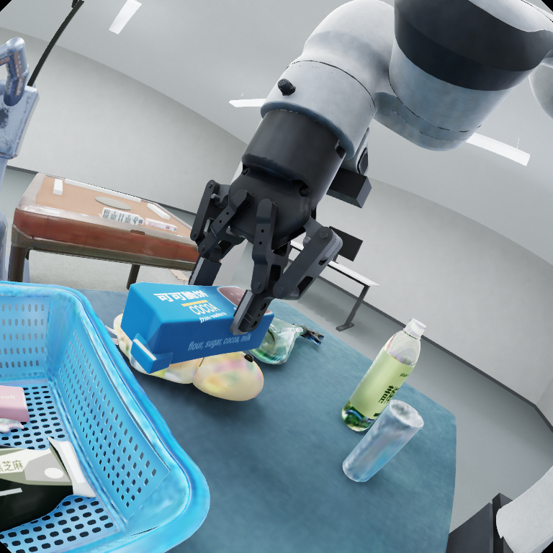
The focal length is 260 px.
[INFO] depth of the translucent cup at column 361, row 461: 0.262m.
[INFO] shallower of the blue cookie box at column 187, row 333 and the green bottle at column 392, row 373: The blue cookie box.
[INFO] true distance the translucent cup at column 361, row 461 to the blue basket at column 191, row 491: 0.245m.
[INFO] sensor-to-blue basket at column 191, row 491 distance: 0.107m.
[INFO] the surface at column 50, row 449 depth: 0.127m.
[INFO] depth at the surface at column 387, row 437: 0.248m.
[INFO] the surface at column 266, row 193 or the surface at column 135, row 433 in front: The surface at column 135, row 433.
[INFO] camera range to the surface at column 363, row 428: 0.370m.
